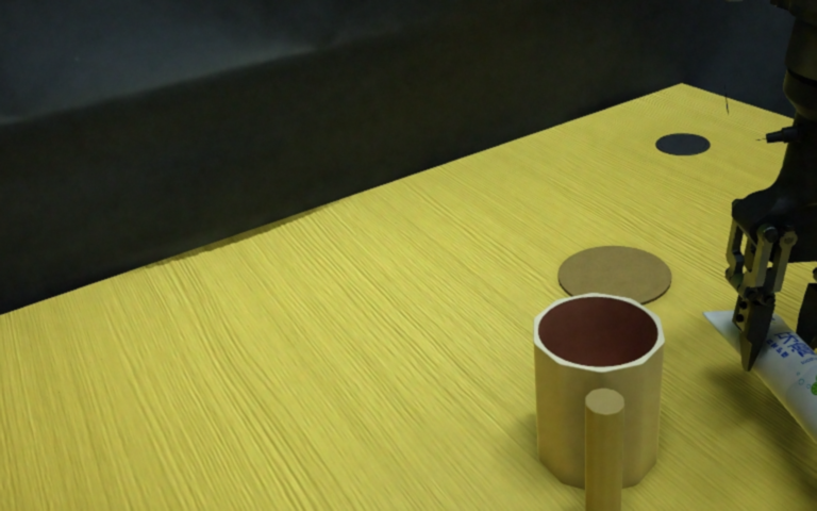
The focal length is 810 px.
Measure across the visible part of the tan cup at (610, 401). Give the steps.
Physical span: about 7.8 cm
Opposite edges: (536, 401), (660, 401)
Span in the image = 660 - 536 = 124 px
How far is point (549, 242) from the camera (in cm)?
80.7
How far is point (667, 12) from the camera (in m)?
1.068
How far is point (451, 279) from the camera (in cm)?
76.9
